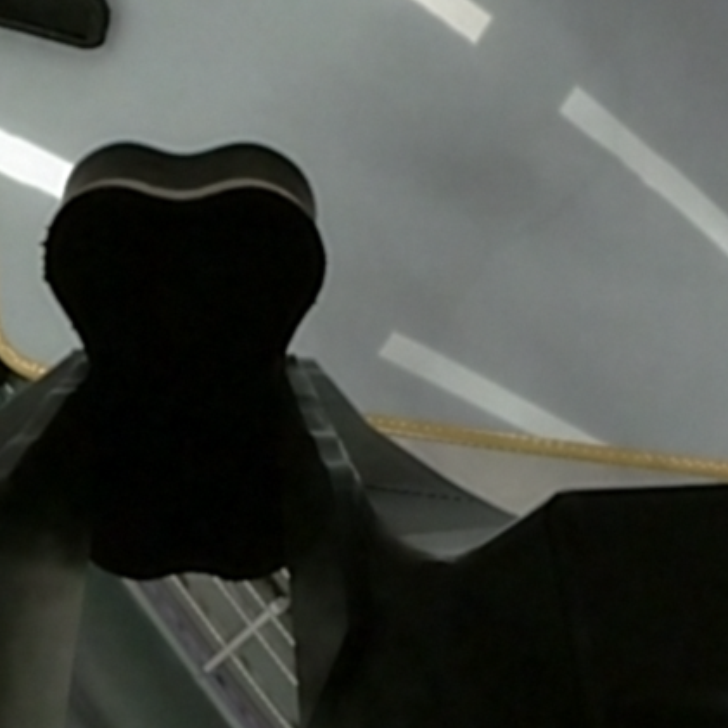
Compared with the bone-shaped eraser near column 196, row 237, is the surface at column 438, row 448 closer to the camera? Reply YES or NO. NO.
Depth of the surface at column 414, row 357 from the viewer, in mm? 258
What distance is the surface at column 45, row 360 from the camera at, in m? 0.278
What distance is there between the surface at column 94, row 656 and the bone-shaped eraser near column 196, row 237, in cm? 50.8
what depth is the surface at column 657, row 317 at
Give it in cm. 24.2
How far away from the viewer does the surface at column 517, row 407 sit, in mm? 260
